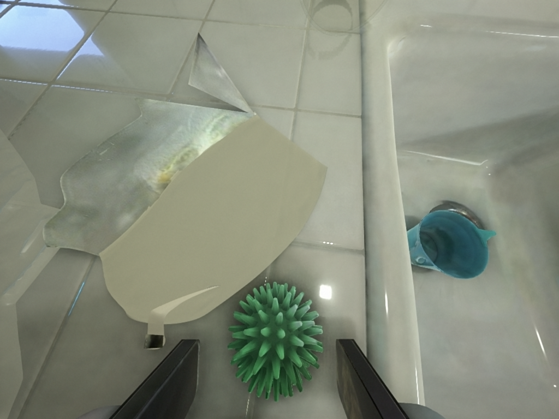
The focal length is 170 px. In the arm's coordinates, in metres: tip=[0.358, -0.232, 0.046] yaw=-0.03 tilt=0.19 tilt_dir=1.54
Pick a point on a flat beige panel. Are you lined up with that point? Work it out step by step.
Flat beige panel: pixel (183, 232)
Spot straight below the gripper: (269, 351)
Gap right in the image ≈ -0.057 m
Gap up in the image ≈ 0.059 m
Image right, in the arm's axes = (cos(yaw), sin(yaw)) = (cos(-0.03), sin(-0.03)) = (1.000, -0.030)
Image up, in the arm's axes = (-sin(yaw), cos(yaw)) = (0.030, 1.000)
Move = gap right × image right + gap up × image up = -0.057 × (1.000, -0.030) + 0.059 × (0.030, 1.000) = (-0.055, 0.061) m
Target = tip + move = (0.358, -0.232) + (-0.055, 0.061) = (0.303, -0.171) m
Length of the move = √((-0.055)² + 0.061²) = 0.082 m
Lined up (within 0.02 m)? 0.082 ≥ 0.02, so no
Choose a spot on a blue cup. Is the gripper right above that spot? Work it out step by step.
Blue cup: pixel (463, 246)
Spot straight below the gripper: (269, 351)
Gap right in the image ≈ 0.288 m
Gap up in the image ≈ 0.070 m
Image right, in the arm's axes = (cos(yaw), sin(yaw)) = (cos(-0.03), sin(-0.03)) = (1.000, -0.030)
Image up, in the arm's axes = (-sin(yaw), cos(yaw)) = (0.030, 1.000)
Move = gap right × image right + gap up × image up = 0.288 × (1.000, -0.030) + 0.070 × (0.030, 1.000) = (0.290, 0.061) m
Target = tip + move = (0.358, -0.232) + (0.290, 0.061) = (0.648, -0.171) m
Length of the move = √(0.290² + 0.061²) = 0.296 m
Lined up (within 0.02 m)? 0.296 ≥ 0.02, so no
